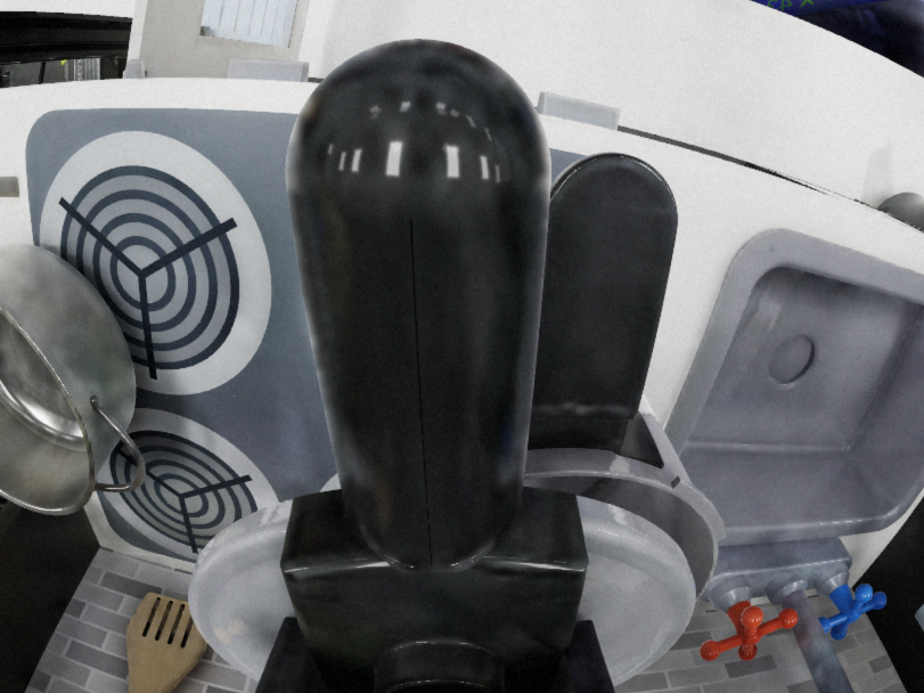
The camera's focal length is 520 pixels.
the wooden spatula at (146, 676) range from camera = 7.8 inches
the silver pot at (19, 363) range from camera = 8.0 inches
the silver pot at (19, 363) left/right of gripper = left
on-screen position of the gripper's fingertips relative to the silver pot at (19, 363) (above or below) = below
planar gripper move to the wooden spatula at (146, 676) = 6.3 inches left, 5.3 inches down
